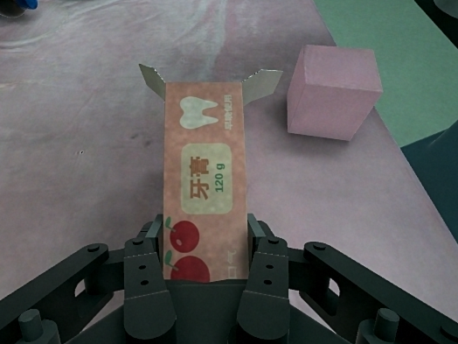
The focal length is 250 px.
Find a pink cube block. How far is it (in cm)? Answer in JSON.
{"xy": [319, 84], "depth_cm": 22.9}
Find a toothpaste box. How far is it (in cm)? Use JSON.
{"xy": [218, 151], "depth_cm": 13.8}
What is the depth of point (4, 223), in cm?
23.3
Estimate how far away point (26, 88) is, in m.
0.34
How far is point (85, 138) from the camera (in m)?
0.29
